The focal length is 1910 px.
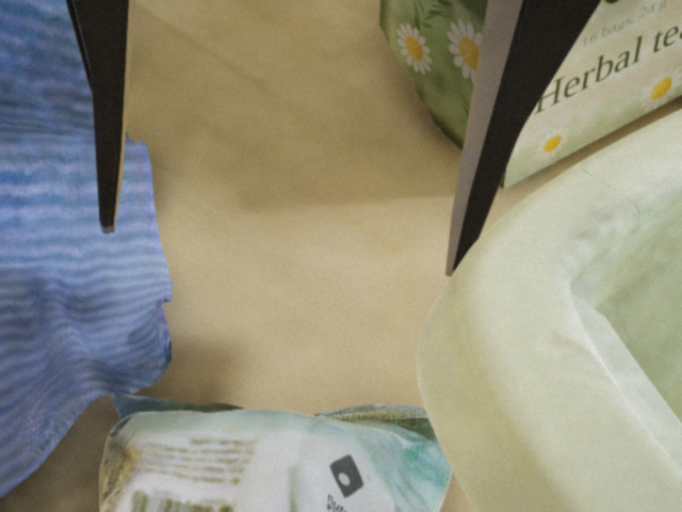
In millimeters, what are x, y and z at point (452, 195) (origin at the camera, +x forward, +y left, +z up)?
(557, -32, 18)

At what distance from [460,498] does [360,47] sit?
17.4 centimetres

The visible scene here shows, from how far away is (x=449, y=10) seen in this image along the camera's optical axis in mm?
542

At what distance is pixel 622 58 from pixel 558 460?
35.0 centimetres

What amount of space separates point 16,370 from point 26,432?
27 millimetres

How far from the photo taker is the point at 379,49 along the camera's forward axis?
0.600 metres

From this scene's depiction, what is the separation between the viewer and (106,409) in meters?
0.500

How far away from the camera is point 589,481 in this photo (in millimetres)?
214

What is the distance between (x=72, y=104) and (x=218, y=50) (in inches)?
2.13

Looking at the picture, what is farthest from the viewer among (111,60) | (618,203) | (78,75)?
(78,75)

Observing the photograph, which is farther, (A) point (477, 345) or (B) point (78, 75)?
(B) point (78, 75)

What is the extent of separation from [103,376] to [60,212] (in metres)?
0.091

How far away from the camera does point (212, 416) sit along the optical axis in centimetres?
44.4

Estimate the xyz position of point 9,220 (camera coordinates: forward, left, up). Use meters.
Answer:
(0.534, 0.093, 0.010)

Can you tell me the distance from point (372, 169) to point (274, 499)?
0.165 m

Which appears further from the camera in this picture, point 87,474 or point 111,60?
point 87,474

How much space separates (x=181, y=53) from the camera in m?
0.596

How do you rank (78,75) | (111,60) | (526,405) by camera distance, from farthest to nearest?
(78,75) > (111,60) > (526,405)

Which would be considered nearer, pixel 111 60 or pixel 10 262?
pixel 111 60

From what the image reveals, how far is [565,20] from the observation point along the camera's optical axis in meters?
0.385

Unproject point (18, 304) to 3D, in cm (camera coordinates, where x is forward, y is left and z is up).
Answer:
(50.8, 8.6, -1.3)

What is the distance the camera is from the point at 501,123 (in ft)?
1.305

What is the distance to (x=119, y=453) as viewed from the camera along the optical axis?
44.0cm
